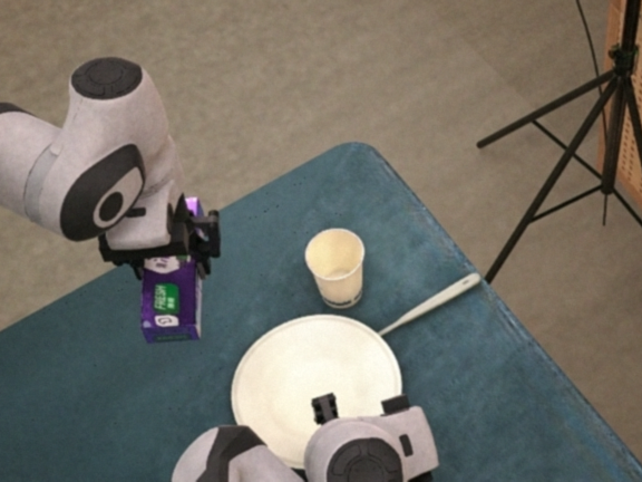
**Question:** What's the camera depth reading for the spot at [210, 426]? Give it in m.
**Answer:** 1.57

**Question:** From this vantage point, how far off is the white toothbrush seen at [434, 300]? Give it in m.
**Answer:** 1.63

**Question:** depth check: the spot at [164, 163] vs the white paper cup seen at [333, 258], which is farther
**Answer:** white paper cup seen at [333, 258]

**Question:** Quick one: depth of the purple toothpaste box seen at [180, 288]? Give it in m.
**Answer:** 1.50

